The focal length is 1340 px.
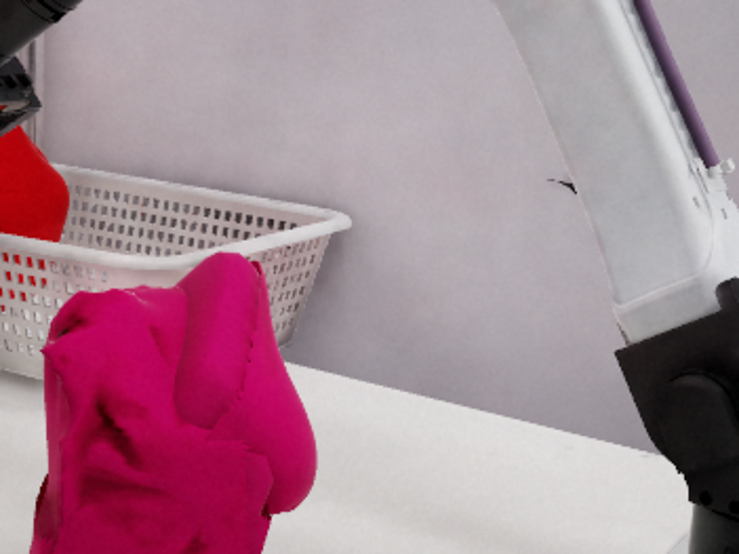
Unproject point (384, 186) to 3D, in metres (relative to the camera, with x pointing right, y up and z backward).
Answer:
(0.011, 0.070, -1.036)

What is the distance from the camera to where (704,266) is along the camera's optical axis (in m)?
0.55

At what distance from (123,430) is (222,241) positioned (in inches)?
23.52

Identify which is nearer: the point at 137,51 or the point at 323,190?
the point at 323,190

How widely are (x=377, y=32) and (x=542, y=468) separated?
1.219ft

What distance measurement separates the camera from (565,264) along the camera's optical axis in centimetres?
96.4

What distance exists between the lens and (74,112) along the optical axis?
1198mm

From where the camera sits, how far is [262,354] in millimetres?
545

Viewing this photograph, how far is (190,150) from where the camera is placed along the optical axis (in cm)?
113.3

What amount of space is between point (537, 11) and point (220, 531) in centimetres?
26.0

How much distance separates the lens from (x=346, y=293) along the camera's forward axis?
3.518ft

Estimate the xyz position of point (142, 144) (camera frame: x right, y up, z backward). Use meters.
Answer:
(-0.197, 0.115, -1.161)

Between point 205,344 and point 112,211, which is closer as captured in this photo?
point 205,344

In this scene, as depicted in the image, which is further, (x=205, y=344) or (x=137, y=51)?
(x=137, y=51)

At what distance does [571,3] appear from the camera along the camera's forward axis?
575 mm

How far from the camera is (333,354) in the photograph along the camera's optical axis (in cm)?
108.9

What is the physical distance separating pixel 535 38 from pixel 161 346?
0.698 feet
